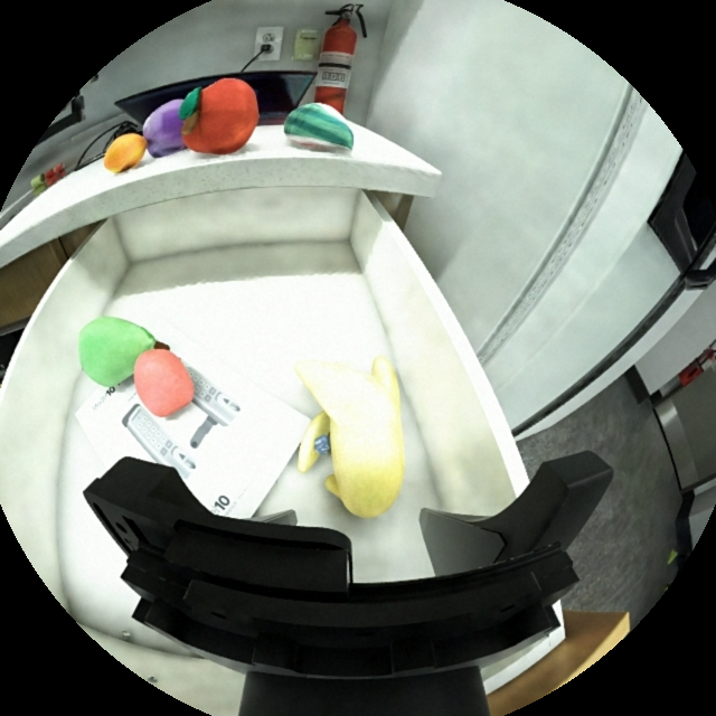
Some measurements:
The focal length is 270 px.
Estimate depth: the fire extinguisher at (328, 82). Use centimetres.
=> 39.2cm
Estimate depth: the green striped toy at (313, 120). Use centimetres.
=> 16.1cm
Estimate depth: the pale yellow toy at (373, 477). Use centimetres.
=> 14.8cm
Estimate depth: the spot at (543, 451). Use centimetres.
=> 101.3cm
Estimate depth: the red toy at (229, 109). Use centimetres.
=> 12.7cm
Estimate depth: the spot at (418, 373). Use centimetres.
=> 21.9cm
